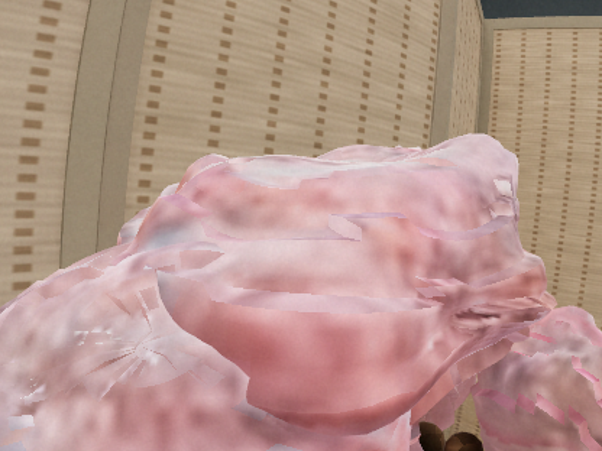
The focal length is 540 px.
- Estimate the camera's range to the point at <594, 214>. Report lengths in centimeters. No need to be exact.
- Roughly 102 cm from the viewpoint.
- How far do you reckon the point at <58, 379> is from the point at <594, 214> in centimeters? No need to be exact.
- Best guess: 116 cm.
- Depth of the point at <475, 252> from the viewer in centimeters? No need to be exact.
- Approximately 6 cm.
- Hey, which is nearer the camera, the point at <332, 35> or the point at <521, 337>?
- The point at <521, 337> is nearer the lens.
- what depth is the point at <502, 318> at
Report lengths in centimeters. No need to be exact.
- The camera is 6 cm from the point at <502, 318>.
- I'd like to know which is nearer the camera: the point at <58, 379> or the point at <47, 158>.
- It's the point at <58, 379>.
